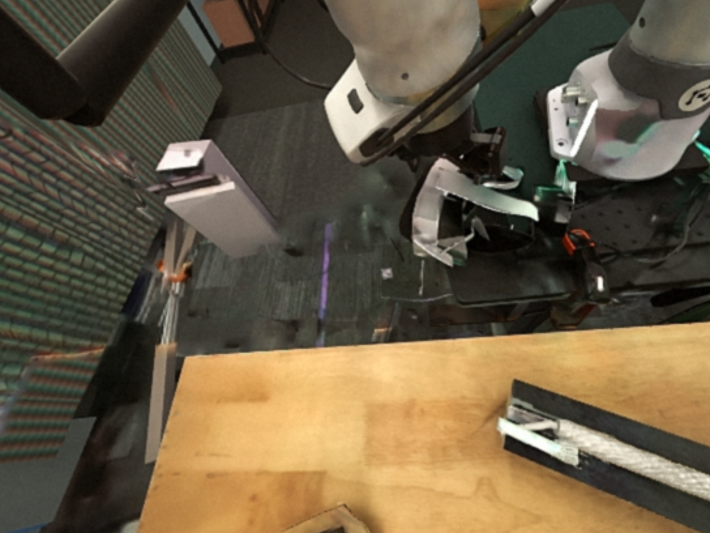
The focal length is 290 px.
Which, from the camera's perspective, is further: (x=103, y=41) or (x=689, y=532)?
(x=689, y=532)

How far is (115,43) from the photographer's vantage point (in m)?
0.172

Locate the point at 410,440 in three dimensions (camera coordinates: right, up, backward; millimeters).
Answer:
(71, -209, -337)

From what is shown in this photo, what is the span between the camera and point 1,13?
0.127 metres

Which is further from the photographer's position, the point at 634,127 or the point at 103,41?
the point at 634,127

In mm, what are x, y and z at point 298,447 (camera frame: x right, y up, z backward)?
(-66, -229, -368)

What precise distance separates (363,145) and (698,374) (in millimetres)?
443

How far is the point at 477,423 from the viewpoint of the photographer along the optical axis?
0.326m

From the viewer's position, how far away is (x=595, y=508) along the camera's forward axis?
26.5 cm

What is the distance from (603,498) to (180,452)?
0.502m

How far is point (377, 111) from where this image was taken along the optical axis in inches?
8.64

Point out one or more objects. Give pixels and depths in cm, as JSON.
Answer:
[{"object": "white rope", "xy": [679, 473], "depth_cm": 21.1}, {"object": "white strapped gear", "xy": [450, 203], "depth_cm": 37.8}]

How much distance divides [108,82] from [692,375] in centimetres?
57.0

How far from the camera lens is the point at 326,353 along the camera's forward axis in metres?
0.416

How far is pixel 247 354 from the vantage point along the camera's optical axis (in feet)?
1.470

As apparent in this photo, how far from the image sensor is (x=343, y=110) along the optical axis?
0.241 m

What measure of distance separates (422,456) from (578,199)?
0.417 m

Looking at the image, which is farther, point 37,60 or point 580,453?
point 580,453
